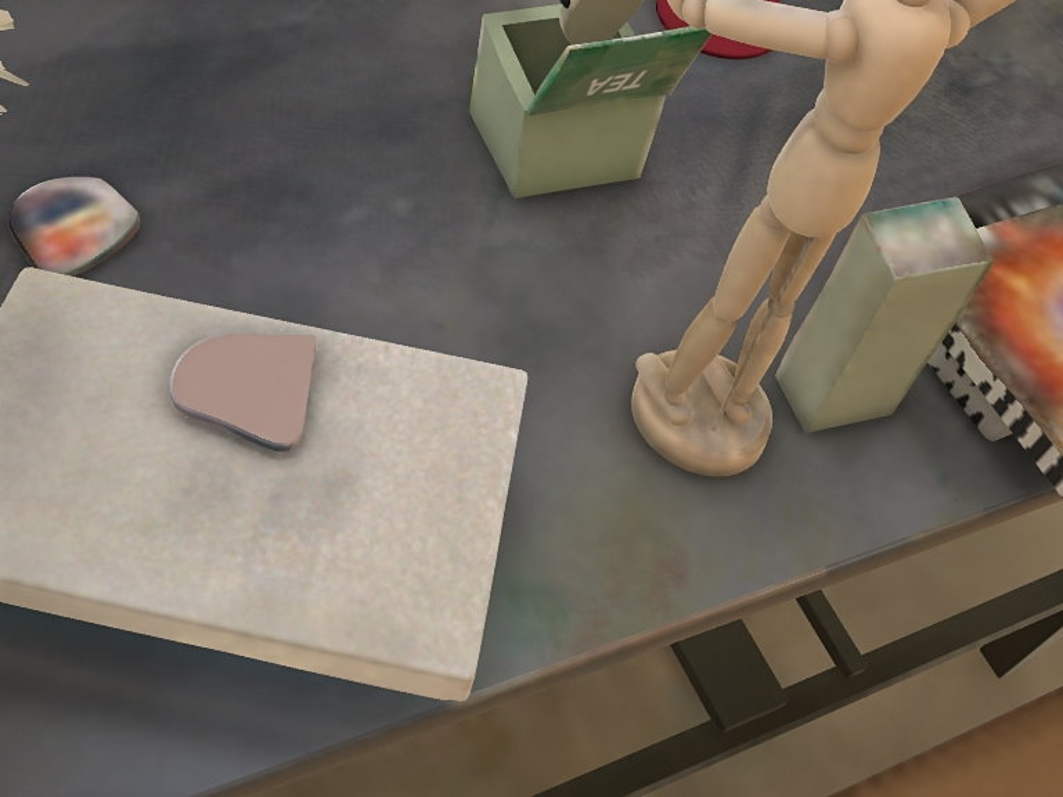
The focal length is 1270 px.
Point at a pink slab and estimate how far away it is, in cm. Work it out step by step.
Position in the image: (262, 411)
Edges: (171, 375), (308, 395)
Size in the image = sqrt((308 - 171)^2 + (395 - 375)^2) = 138 px
True size ≈ 5.7 cm
Distance = focal length * true size / size in the image = 1270 * 5.7 / 138 = 52.5 cm
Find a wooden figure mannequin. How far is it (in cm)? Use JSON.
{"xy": [701, 436], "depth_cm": 64.1}
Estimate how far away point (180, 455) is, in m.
0.521
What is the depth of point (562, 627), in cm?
59.3
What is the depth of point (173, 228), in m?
0.690
